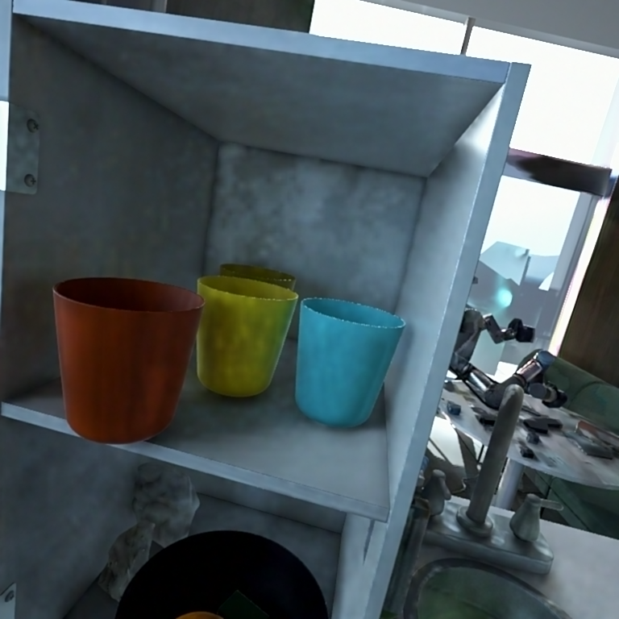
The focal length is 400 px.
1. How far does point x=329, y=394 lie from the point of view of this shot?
Approx. 279 millimetres.
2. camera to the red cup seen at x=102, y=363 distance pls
Approx. 200 millimetres.
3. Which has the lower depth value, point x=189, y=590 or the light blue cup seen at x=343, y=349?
The light blue cup seen at x=343, y=349.
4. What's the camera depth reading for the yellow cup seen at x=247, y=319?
Approx. 283 millimetres.
